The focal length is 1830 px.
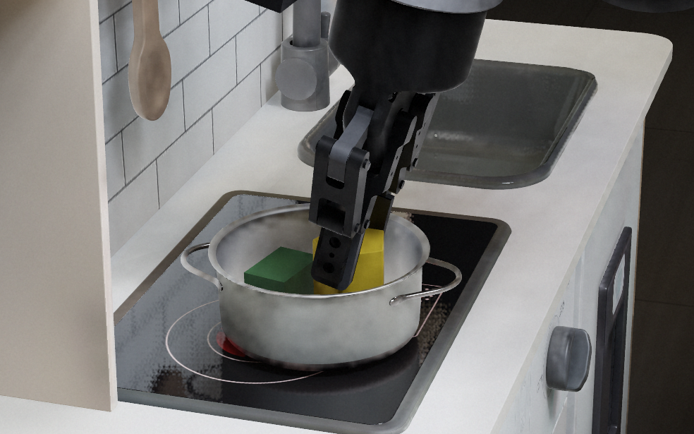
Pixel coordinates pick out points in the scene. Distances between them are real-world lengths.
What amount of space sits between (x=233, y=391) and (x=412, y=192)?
29.2 cm

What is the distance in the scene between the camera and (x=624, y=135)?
4.286 ft

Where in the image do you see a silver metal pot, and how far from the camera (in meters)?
(294, 346), 0.969 meters

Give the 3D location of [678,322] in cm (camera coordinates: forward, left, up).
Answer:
(224.8, -40.8, -12.9)

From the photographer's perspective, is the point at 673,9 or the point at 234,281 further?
the point at 234,281

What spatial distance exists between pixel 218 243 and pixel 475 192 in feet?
0.841

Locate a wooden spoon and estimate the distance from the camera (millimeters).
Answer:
(145,62), 1071 millimeters

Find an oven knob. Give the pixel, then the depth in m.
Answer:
(576, 346), 1.133 m

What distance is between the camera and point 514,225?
3.826 ft

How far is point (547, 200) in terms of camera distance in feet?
3.946

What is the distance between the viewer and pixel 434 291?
98.1cm

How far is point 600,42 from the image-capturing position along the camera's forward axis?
149.7 centimetres

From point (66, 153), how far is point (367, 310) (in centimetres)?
18.1

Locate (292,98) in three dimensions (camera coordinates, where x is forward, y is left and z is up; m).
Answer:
(1.352, 0.040, 0.088)

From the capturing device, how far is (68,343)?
0.945 m

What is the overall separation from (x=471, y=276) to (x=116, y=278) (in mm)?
213

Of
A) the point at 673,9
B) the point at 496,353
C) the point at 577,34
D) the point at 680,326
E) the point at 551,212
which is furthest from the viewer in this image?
the point at 680,326

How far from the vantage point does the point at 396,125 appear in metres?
0.932

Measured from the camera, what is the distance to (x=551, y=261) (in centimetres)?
111.7

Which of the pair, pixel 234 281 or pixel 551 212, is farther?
pixel 551 212
